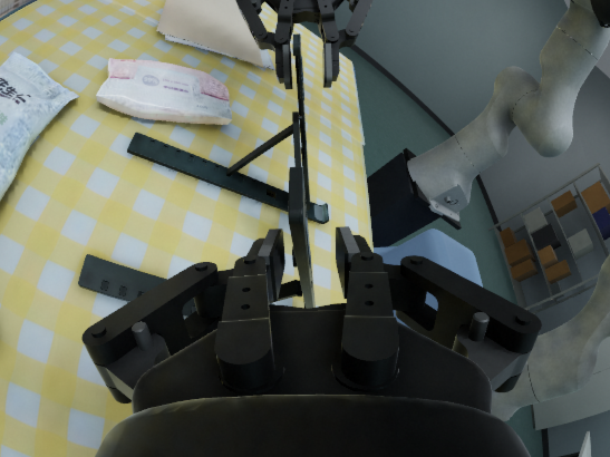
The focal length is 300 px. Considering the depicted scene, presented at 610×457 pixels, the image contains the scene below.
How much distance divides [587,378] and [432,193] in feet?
1.682

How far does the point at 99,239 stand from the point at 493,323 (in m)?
0.284

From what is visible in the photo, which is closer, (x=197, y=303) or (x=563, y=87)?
(x=197, y=303)

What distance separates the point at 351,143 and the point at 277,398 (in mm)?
589

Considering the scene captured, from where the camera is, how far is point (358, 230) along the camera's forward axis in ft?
1.501

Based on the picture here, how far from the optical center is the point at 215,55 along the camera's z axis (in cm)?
44.2

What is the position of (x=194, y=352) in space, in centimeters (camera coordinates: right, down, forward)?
(-2.8, 3.1, 6.7)

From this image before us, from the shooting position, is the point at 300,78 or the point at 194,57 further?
the point at 194,57

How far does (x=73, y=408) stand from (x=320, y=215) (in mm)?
358

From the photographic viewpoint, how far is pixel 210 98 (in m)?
0.350

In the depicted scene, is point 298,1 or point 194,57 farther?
point 194,57

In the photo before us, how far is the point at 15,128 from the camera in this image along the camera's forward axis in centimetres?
16.8

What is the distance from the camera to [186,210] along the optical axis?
0.296 meters

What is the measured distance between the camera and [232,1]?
0.566 m

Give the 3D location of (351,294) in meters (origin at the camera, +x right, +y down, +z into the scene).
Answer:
(0.013, 0.018, 0.080)

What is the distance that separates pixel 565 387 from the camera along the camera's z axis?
0.264 meters

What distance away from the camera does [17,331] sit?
0.480 feet

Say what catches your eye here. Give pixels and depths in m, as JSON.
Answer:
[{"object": "black laptop stand", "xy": [174, 155], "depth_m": 0.305}]
